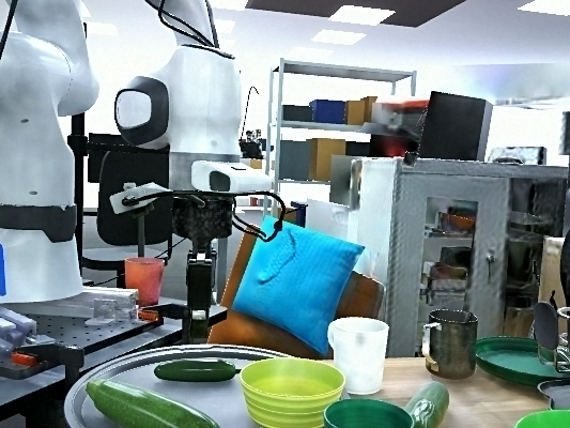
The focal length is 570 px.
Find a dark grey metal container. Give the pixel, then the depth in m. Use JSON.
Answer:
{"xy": [453, 340], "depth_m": 0.783}

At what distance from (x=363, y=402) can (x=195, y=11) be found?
22.53 inches

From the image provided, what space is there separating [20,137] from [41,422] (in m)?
0.391

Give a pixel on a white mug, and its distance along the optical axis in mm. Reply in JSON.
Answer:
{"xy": [368, 350], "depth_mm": 718}

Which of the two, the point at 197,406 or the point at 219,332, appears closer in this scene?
the point at 197,406

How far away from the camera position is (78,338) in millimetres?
855

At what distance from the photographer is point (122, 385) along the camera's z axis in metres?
0.618

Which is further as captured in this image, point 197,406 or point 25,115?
point 25,115

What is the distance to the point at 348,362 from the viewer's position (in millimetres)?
725

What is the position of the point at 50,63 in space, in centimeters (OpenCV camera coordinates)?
(-33.4, -21.5, 82.5)

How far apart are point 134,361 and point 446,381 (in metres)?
0.433

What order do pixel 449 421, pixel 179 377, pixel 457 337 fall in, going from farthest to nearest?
pixel 457 337, pixel 179 377, pixel 449 421

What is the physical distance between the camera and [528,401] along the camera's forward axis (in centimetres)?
72.7

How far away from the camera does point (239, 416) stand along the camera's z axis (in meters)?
0.645

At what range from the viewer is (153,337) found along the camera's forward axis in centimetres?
91.7

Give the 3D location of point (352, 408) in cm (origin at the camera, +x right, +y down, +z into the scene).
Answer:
(6.0, 17.2, 50.4)

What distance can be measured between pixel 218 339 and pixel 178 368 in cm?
185.6

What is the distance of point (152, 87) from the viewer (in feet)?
2.286

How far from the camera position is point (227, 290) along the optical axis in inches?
99.20
